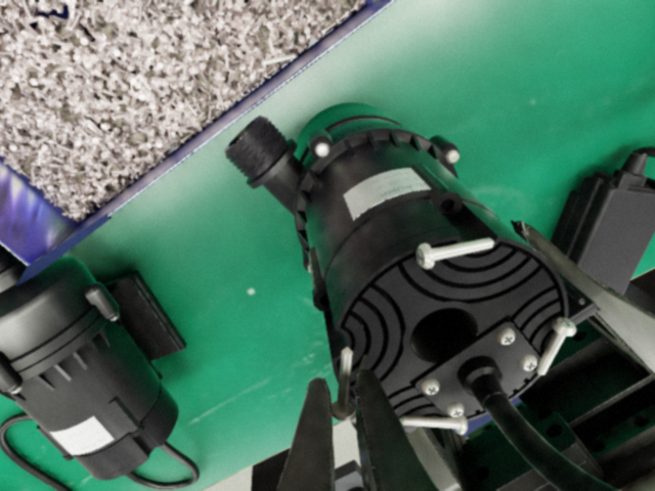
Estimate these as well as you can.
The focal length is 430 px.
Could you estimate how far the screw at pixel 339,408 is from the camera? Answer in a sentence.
The screw at pixel 339,408 has a depth from the camera of 103 mm.
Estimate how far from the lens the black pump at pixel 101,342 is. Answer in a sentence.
Relative to the camera, the black pump at pixel 101,342 sits at a depth of 245 mm.
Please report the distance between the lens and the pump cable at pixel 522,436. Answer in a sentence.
Measured from the camera, the pump cable at pixel 522,436 is 95 mm away.
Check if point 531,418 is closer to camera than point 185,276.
yep
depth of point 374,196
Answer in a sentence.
The estimated depth of point 374,196 from the camera is 128 mm.
